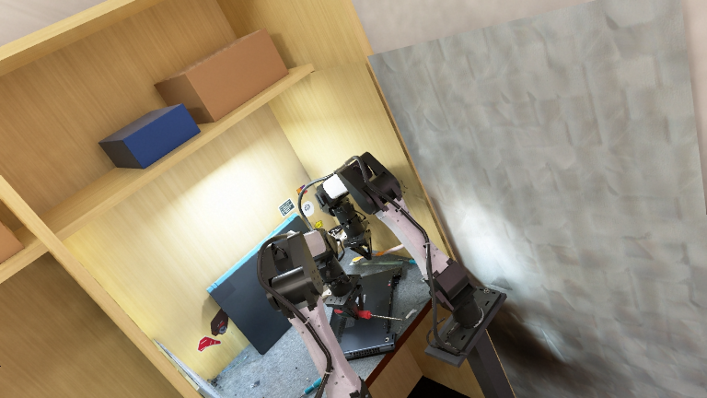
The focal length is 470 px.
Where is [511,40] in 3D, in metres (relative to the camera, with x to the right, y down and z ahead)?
(0.267, -0.269, 0.791)

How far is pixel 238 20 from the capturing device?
1.26 meters

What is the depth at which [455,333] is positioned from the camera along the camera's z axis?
1080 mm

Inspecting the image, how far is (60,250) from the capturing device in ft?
2.23

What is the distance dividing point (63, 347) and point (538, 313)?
1.17 meters

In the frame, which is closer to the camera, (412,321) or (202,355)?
(412,321)

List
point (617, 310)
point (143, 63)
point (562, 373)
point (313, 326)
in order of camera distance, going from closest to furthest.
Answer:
point (313, 326) → point (617, 310) → point (143, 63) → point (562, 373)

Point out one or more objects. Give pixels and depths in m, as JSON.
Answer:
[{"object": "large brown box", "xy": [213, 93], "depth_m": 1.053}, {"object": "small blue box", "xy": [151, 141], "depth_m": 0.974}]

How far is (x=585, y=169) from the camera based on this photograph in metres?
0.85

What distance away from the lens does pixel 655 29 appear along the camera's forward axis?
0.64m

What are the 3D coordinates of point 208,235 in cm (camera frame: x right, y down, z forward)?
(-40.5, 10.2, 130.5)

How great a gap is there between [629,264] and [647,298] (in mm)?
91

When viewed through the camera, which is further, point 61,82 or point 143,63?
point 143,63

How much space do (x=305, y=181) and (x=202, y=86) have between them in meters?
0.54

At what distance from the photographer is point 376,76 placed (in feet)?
3.47

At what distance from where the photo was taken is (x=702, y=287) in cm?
84.4

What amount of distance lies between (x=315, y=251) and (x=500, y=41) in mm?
549

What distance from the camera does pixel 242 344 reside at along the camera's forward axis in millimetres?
1396
